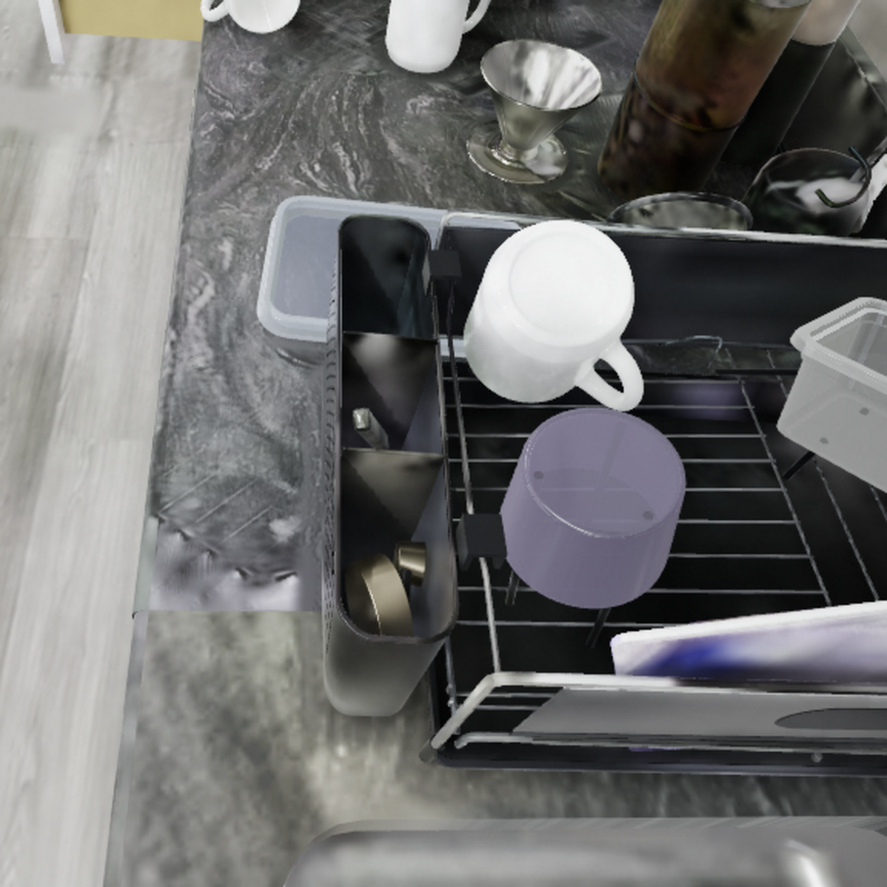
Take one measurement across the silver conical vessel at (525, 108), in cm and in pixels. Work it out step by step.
True size ≈ 13.2 cm
Endpoints: (494, 178), (556, 43)
Apparent size = √((556 - 494)² + (178 - 43)²) = 149 px
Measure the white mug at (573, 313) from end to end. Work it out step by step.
True size ≈ 8.0 cm
Endpoints: (472, 304), (629, 318)
Apparent size = √((629 - 472)² + (318 - 304)²) = 158 px
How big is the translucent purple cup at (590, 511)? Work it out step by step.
True size ≈ 9.1 cm
Endpoints: (560, 603), (624, 412)
Apparent size = √((624 - 560)² + (603 - 412)²) = 201 px
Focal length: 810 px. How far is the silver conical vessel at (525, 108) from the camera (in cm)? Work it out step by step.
Depth = focal length × true size / apparent size = 810 × 13.2 / 149 = 71.8 cm
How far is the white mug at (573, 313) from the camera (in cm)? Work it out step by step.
Depth = focal length × true size / apparent size = 810 × 8.0 / 158 = 41.0 cm
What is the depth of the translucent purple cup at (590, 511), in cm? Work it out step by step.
Depth = focal length × true size / apparent size = 810 × 9.1 / 201 = 36.7 cm
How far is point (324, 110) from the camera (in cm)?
80.1
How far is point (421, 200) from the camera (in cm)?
73.5
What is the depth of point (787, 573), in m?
0.535
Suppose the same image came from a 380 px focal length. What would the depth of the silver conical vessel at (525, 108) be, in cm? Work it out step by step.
Depth = focal length × true size / apparent size = 380 × 13.2 / 149 = 33.7 cm
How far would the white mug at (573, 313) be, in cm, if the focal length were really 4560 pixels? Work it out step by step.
Depth = focal length × true size / apparent size = 4560 × 8.0 / 158 = 230.9 cm
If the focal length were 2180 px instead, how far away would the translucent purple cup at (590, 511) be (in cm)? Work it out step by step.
Depth = focal length × true size / apparent size = 2180 × 9.1 / 201 = 98.7 cm
